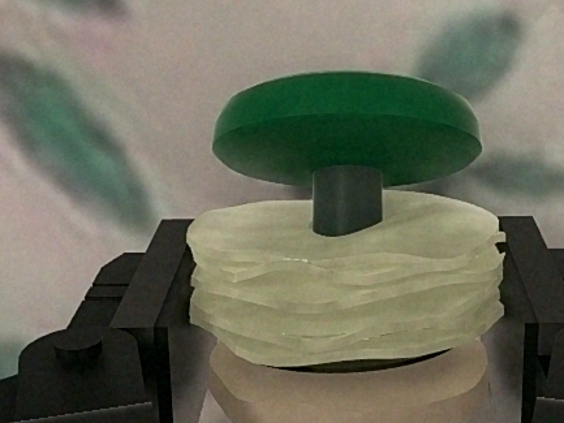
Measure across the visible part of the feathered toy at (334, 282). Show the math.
Real size: about 3.8 cm
Opposite edges: (191, 282), (501, 282)
Size in the image = 501 - 191 = 310 px
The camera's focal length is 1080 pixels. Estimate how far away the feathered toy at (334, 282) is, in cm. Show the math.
Depth = focal length * real size / size in the image = 1080 * 3.8 / 310 = 13.2 cm
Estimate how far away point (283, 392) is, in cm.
12.9
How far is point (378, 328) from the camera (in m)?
0.123
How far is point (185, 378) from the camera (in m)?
0.132
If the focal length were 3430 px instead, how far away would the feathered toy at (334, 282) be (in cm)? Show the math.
Depth = focal length * real size / size in the image = 3430 * 3.8 / 310 = 42.0 cm
